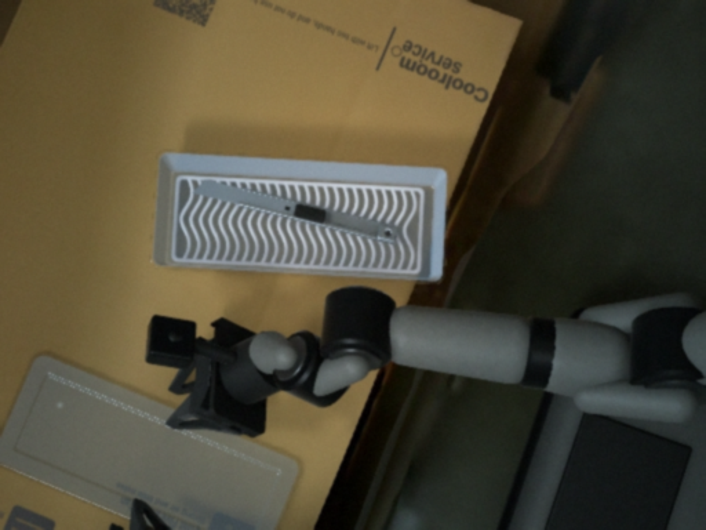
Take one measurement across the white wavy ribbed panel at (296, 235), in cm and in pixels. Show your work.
True size ≈ 8.8 cm
Edges: (295, 268), (300, 180)
Apparent size = sqrt((300 - 295)^2 + (268 - 180)^2) = 88 px
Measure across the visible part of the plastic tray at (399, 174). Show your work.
True size ≈ 28.8 cm
Edges: (153, 208), (447, 225)
Apparent size = sqrt((447 - 153)^2 + (225 - 208)^2) = 294 px
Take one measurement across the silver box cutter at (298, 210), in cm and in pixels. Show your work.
True size ≈ 20.2 cm
Edges: (198, 186), (396, 235)
Apparent size = sqrt((396 - 198)^2 + (235 - 186)^2) = 204 px
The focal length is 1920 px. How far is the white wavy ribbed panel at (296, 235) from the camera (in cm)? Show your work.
Depth = focal length * true size / apparent size = 1920 * 8.8 / 88 = 192.0 cm
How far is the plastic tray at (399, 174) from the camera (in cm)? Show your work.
Depth = focal length * true size / apparent size = 1920 * 28.8 / 294 = 188.1 cm
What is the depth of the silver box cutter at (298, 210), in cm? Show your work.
Depth = focal length * true size / apparent size = 1920 * 20.2 / 204 = 190.1 cm
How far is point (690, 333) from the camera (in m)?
1.639
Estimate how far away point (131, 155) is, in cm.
191.6
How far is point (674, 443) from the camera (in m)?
2.500
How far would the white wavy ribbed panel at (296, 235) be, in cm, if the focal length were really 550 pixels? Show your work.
Depth = focal length * true size / apparent size = 550 * 8.8 / 88 = 55.0 cm
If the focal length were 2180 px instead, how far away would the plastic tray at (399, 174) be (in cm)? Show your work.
Depth = focal length * true size / apparent size = 2180 * 28.8 / 294 = 213.6 cm
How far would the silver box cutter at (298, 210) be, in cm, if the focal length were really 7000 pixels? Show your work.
Depth = focal length * true size / apparent size = 7000 * 20.2 / 204 = 693.1 cm
